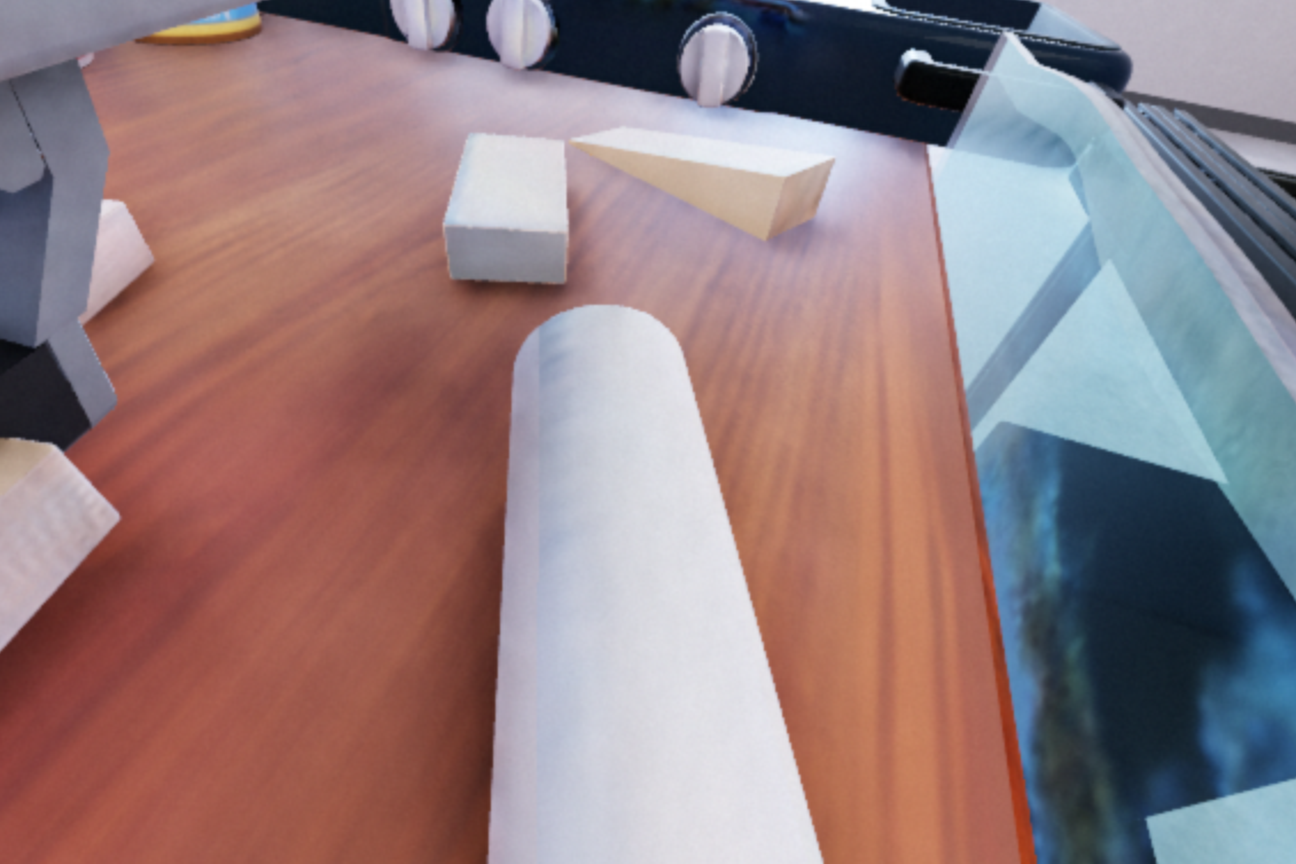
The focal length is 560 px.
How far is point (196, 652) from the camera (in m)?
0.074
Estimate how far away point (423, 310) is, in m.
0.131
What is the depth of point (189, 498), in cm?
9.0
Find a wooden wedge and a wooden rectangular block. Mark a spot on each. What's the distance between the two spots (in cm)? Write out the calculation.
Wooden wedge: at (744, 191), depth ~ 17.0 cm
Wooden rectangular block: at (524, 202), depth ~ 14.3 cm
Difference across the image ~ 6.4 cm
Depth difference = 17.0 - 14.3 = 2.7 cm
Distance = sqrt(difference across the image**2 + depth difference**2) = sqrt(6.4**2 + 2.7**2) = 6.9 cm
